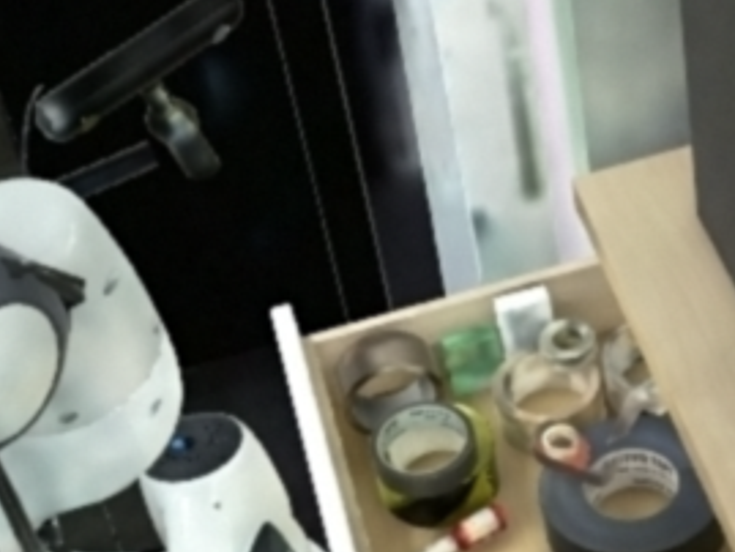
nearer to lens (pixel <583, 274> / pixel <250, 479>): pixel <250, 479>
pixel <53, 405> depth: 1.00 meters
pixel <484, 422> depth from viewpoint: 1.77 meters
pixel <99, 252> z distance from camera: 0.99 meters
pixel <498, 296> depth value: 1.84 meters
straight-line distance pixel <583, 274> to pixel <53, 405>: 0.92 meters
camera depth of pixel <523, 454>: 1.80 meters
